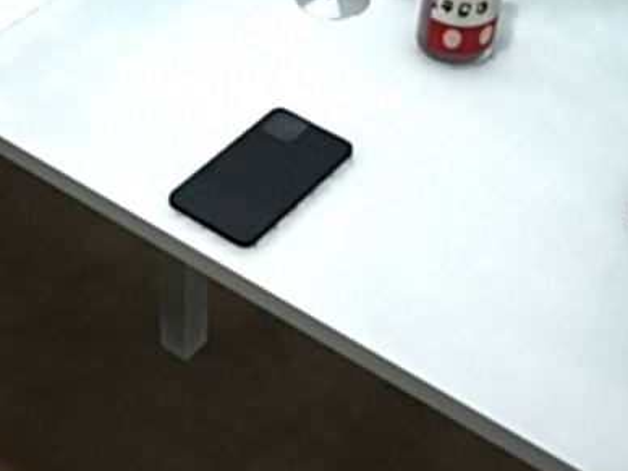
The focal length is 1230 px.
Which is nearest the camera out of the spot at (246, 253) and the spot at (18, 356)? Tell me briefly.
It looks like the spot at (246, 253) is nearer.
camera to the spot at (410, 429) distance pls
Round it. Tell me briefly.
Roughly 180 centimetres from the viewpoint.
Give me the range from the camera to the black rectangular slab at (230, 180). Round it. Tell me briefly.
The camera is 105 centimetres from the black rectangular slab at (230, 180).
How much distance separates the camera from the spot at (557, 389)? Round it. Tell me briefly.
Around 93 centimetres.
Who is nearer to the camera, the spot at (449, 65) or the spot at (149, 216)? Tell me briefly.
It's the spot at (149, 216).
